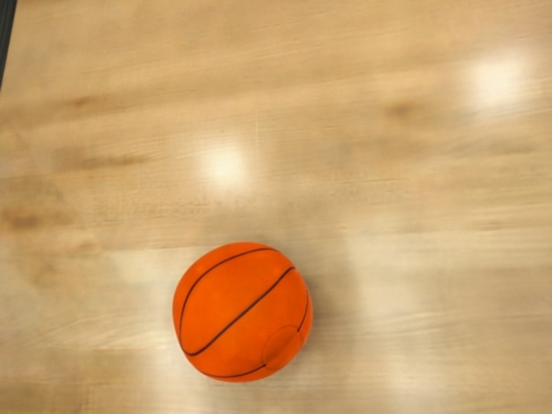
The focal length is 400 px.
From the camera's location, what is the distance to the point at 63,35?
1.403ft

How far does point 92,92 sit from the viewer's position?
397mm

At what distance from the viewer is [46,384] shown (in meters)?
0.33

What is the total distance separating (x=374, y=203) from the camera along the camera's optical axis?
0.984ft

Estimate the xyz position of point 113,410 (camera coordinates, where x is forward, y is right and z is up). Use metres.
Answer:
(0.311, -0.125, -0.156)

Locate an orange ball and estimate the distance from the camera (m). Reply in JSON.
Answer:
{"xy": [246, 284], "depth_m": 0.226}

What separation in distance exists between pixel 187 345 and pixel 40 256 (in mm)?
209

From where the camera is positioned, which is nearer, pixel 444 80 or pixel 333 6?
pixel 444 80

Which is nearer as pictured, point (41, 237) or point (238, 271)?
point (238, 271)

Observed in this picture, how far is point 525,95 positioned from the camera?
292 mm

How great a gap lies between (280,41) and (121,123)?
0.17 meters

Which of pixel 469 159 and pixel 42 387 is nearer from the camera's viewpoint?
pixel 469 159

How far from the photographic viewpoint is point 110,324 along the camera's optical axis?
1.081 ft

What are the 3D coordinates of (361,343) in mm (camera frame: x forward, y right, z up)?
(278, 59, -94)

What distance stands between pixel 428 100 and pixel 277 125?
11.9cm

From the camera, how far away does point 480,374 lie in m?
0.26

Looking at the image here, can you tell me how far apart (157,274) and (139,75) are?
7.60 inches

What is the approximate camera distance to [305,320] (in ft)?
0.80
